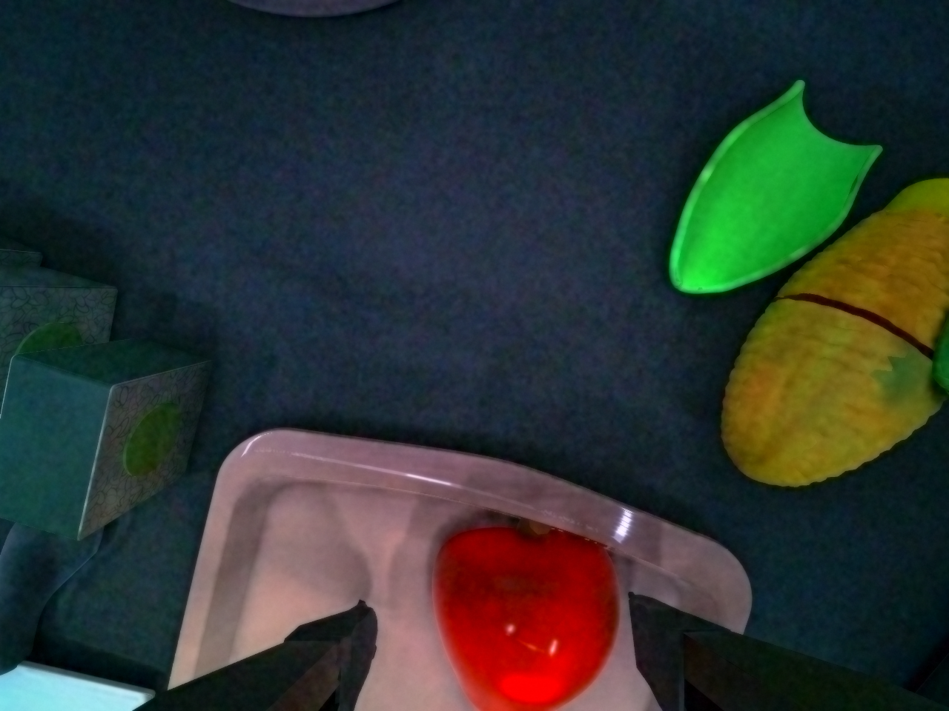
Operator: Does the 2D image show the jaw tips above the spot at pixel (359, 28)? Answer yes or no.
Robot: no
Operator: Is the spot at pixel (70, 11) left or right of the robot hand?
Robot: left
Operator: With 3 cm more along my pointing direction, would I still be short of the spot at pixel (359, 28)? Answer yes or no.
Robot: no
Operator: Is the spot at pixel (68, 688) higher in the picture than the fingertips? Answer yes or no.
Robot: no
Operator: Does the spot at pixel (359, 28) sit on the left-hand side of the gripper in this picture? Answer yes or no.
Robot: yes
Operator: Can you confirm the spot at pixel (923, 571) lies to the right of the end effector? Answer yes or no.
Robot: yes
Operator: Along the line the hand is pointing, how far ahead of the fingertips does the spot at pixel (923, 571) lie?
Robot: approx. 0.01 m
